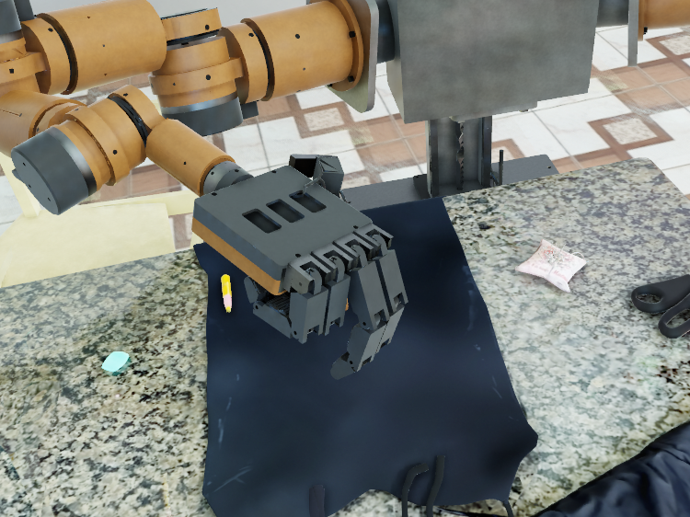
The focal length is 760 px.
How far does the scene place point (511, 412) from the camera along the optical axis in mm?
794

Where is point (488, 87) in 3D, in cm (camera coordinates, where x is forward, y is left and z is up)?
(132.3, -24.9, 29.5)

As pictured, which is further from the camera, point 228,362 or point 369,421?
point 228,362

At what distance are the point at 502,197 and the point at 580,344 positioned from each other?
0.293 meters

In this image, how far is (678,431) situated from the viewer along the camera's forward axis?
2.488 feet

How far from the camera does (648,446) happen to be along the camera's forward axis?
75.1cm

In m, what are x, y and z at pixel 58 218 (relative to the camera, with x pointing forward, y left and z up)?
(1.901, 0.713, 0.100)

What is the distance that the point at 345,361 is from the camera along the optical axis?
73.4cm

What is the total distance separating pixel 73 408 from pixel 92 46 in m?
0.463

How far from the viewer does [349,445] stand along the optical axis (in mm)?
791

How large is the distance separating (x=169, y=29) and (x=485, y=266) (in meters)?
0.558

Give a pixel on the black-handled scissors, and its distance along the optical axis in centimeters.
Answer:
(680, 287), 90.6 centimeters

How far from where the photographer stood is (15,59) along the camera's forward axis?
3.032 ft

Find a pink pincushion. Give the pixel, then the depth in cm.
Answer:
(546, 269), 94.2 cm

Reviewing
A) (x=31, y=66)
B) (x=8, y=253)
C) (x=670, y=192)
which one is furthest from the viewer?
(x=8, y=253)

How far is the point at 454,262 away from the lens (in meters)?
0.991

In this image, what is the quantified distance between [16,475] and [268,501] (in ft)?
0.957

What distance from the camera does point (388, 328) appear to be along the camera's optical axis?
0.734 meters

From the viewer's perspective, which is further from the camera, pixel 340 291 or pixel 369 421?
pixel 369 421
